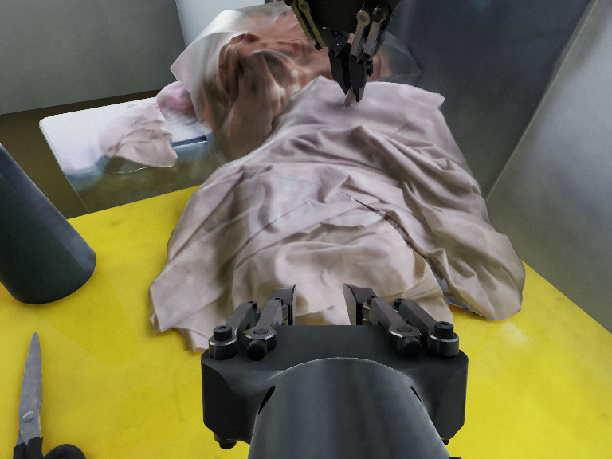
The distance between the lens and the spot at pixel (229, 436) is 10.5 cm.
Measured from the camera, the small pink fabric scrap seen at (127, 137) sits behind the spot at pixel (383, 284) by 17.3 cm.
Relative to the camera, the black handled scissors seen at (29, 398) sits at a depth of 23.8 cm.
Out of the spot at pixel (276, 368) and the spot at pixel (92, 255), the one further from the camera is the spot at pixel (92, 255).
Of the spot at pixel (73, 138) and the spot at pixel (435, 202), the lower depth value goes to the spot at pixel (435, 202).
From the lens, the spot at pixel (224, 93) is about 46.5 cm away.
